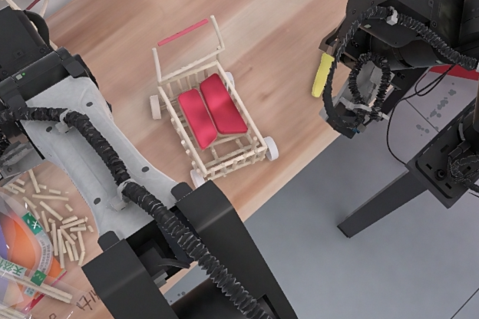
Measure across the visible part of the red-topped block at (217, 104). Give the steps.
Real size ≈ 7.9 cm
Edges: (204, 79), (234, 135)
Size in pixels = √((234 - 204)² + (135 - 79)²) = 64 px
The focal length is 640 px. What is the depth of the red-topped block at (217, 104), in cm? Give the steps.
Distance = focal length · real size / size in pixels = 640 · 7.9 / 64 = 79.0 cm
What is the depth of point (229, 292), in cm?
33.6
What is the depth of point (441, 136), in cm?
86.7
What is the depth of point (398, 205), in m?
1.205
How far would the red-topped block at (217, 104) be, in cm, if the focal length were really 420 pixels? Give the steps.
Distance = focal length · real size / size in pixels = 420 · 7.9 / 64 = 51.8 cm
